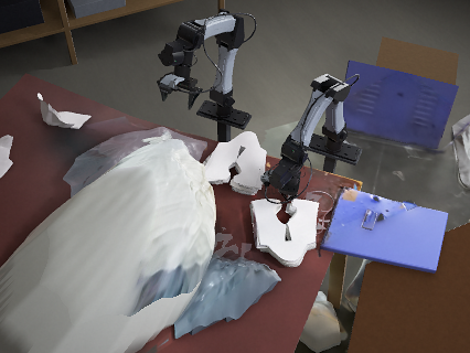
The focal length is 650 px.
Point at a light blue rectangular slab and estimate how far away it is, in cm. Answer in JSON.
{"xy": [406, 227], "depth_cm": 226.6}
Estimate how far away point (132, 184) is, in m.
2.177
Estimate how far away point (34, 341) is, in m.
1.948
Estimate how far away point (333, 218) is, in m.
2.283
